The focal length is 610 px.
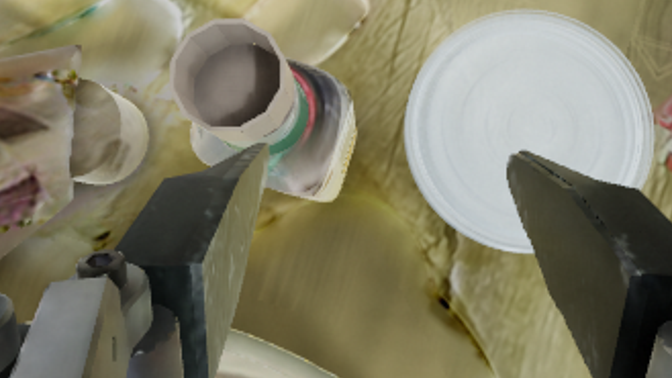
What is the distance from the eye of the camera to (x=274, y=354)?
0.227m

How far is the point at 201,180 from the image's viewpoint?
10.1 centimetres

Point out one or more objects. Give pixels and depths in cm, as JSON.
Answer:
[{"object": "sauce bottle", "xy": [248, 78], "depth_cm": 19.9}]

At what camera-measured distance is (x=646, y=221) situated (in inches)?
3.53

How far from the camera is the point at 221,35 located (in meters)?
0.189

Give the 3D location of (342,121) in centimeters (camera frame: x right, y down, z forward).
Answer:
(0.3, -2.8, 24.7)

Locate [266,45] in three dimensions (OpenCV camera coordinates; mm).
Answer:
(-22, -46, 191)

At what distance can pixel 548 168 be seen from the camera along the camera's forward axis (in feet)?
0.372

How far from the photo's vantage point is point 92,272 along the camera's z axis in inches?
2.65

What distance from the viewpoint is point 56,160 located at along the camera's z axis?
0.332 m

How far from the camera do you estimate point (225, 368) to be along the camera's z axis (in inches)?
8.84

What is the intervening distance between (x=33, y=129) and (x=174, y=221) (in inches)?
10.94
